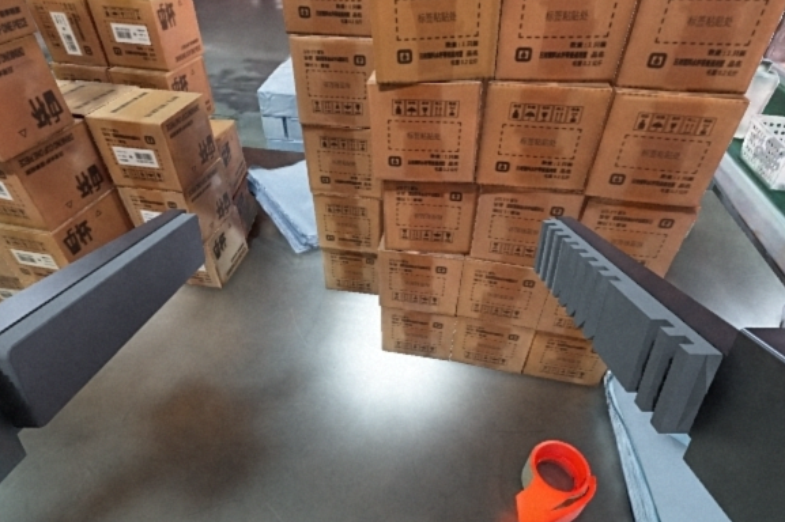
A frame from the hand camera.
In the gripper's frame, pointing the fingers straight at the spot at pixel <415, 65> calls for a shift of 3.5 cm right and 4.4 cm up.
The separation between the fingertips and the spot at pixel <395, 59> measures 43.5 cm.
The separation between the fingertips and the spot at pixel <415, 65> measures 43.6 cm.
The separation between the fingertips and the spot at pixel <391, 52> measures 43.4 cm.
